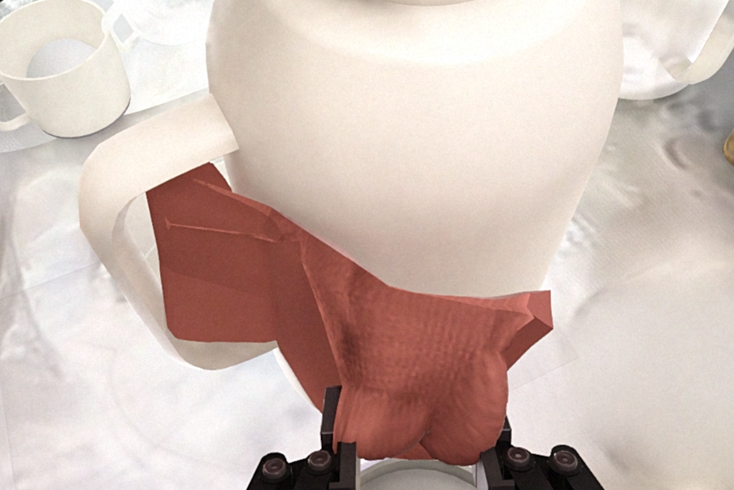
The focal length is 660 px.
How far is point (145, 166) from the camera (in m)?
0.174
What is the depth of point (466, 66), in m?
0.146
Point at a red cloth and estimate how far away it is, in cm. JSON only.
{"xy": [423, 377], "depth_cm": 15.7}
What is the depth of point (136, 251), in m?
0.205
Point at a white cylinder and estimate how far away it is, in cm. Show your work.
Pixel: (80, 99)
Endpoints: (23, 5), (66, 139)
Apparent size = √((66 − 23)² + (139 − 5)²) = 141 px
Actual size ≈ 10.8 cm
Depth = focal length × actual size ÷ apparent size = 660 × 10.8 ÷ 141 = 50.6 cm
